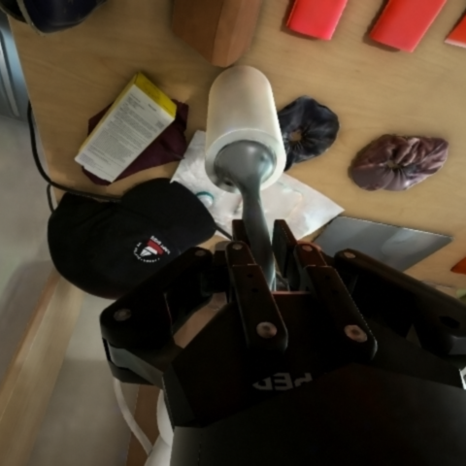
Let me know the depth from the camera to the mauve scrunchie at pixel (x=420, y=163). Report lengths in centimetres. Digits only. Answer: 34.4
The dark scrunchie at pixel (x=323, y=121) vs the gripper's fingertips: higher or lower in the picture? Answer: higher
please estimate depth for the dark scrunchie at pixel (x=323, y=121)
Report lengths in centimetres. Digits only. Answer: 30.8
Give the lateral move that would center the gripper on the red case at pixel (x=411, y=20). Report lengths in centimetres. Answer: 13.7 right
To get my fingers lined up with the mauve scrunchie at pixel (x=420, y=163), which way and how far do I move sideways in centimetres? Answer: 24.0 right
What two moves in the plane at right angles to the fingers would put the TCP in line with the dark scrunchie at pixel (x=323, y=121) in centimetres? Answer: 9.8 right, 5.8 up
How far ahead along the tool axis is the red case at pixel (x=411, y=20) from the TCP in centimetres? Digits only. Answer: 12.5
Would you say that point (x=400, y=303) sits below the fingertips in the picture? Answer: yes
